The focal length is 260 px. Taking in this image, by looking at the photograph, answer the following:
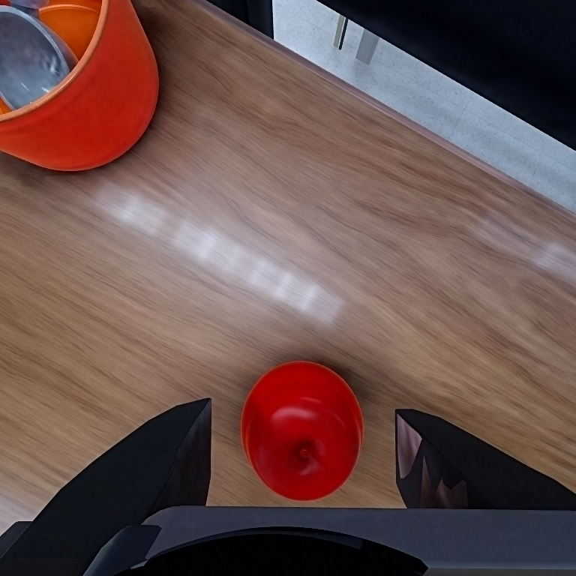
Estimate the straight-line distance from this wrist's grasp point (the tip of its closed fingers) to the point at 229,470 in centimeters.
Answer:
6.5

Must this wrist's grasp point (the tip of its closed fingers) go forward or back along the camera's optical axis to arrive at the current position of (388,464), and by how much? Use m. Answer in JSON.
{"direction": "forward", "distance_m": 0.043}

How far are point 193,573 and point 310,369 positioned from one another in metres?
0.084

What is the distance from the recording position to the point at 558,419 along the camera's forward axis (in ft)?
0.401

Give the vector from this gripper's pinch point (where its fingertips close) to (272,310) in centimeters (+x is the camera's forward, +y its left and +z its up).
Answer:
(4.3, 1.2, 3.5)

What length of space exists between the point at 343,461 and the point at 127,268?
116mm

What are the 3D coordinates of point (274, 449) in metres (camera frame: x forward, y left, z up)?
(0.082, 0.004, -0.050)

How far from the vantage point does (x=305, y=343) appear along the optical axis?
121 mm

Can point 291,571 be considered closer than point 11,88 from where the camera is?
Yes

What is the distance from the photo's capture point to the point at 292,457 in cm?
8.3

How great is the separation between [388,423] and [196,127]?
161 mm

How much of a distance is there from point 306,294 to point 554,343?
117mm

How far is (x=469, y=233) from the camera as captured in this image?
122 millimetres

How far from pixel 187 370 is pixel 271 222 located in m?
0.078

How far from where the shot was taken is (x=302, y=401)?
0.083 metres

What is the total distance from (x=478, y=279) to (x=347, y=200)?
7.0cm

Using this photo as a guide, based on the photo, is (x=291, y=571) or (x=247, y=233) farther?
(x=247, y=233)

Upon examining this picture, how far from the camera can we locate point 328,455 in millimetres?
82

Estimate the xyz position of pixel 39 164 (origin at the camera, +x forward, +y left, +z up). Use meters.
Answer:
(0.112, 0.105, 0.052)

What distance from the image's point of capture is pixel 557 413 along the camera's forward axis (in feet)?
0.401

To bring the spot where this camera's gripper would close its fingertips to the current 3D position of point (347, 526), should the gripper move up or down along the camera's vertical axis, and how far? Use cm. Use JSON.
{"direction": "up", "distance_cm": 3.3}

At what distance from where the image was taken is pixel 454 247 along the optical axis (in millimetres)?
122

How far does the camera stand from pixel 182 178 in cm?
12.0

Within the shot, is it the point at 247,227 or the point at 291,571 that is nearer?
the point at 291,571

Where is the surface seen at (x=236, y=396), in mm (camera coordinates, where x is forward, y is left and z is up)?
(120, 23, -49)
